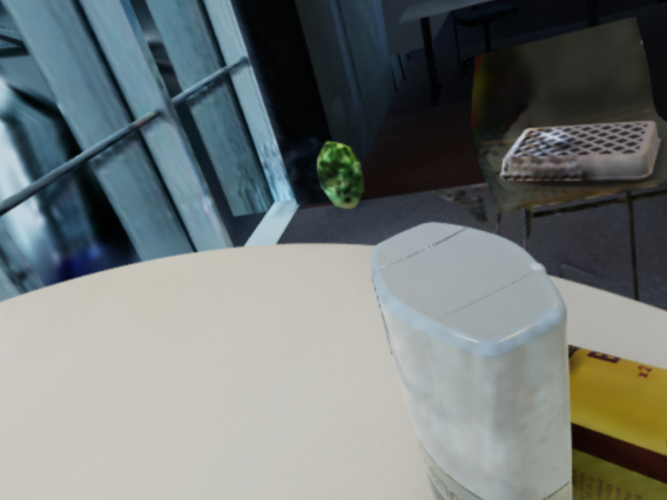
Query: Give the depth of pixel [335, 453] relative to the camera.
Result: 21.2 centimeters.
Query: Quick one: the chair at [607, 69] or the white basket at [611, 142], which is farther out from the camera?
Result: The chair.
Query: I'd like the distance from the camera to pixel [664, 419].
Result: 13.4 centimeters.
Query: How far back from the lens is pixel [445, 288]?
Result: 9.3 centimeters.
